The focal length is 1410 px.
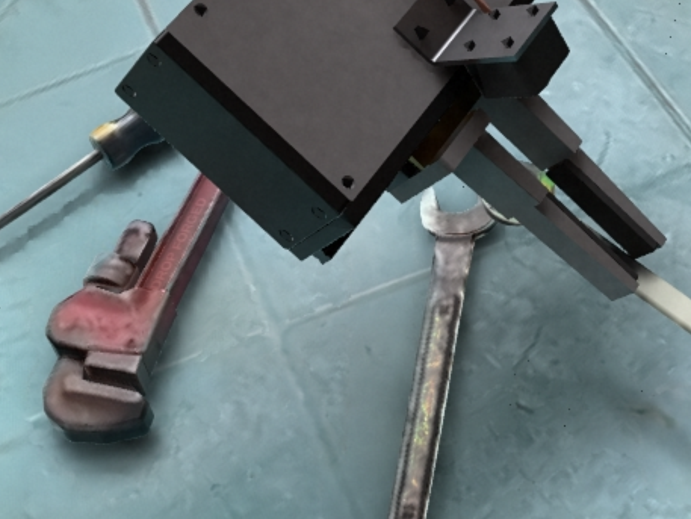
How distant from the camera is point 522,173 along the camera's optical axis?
0.471 meters

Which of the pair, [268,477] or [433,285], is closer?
[268,477]

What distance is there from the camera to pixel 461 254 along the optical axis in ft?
1.807

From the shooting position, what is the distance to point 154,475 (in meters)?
0.518

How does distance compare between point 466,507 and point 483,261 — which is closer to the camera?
point 466,507

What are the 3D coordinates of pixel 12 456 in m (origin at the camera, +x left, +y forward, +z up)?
(0.123, 0.532, -0.072)

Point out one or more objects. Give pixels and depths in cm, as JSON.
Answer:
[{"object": "silver combination wrench", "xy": [407, 478], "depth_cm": 49.4}, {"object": "red pipe wrench", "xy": [138, 323], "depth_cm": 53.7}, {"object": "yellow black screwdriver", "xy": [118, 135], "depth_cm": 59.9}]

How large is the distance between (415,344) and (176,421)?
0.306ft

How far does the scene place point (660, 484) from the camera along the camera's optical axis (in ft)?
1.598

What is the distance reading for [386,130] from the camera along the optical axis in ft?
1.444

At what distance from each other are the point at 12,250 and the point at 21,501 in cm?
12.0

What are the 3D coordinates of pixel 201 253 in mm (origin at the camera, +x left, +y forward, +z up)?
(58, 574, 3)

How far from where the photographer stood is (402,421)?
0.517m

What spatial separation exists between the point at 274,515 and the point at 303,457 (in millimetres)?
24

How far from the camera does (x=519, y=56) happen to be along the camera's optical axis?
428 mm

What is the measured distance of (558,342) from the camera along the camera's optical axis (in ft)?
1.730

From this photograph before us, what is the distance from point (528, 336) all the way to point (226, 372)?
0.376ft
